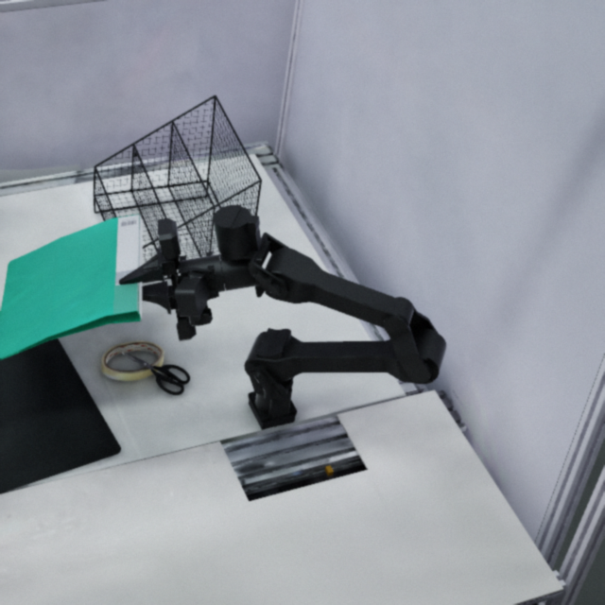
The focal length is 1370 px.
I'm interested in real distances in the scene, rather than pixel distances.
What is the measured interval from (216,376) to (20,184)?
0.636 meters

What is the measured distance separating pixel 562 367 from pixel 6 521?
0.864 m

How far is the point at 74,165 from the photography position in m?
2.756

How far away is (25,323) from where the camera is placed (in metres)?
2.086

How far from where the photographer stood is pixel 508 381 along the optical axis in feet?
7.173

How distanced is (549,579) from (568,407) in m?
0.280

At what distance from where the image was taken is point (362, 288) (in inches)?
81.39

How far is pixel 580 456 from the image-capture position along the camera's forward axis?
2023 millimetres

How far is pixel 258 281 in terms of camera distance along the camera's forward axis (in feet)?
6.697

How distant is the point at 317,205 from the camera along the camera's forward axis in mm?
2795

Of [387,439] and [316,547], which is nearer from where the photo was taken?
[316,547]

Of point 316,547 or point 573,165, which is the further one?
point 316,547

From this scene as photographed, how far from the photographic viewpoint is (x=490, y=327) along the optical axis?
220.8 cm

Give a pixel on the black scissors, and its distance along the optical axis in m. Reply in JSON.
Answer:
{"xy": [165, 367], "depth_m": 2.315}

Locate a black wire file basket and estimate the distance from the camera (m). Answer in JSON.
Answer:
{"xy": [95, 199], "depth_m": 2.573}

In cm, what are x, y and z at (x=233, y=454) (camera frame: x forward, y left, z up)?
(221.9, 11.2, -24.5)

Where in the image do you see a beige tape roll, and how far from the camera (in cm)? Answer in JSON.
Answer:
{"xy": [108, 370], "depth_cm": 229.6}

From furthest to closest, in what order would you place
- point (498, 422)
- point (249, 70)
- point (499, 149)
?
point (249, 70), point (498, 422), point (499, 149)

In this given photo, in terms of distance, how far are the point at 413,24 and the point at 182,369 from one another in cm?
69.1

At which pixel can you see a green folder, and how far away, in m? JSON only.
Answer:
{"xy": [85, 267], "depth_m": 2.161}

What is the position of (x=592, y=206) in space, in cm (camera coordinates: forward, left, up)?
(186.9, -39.4, 13.1)
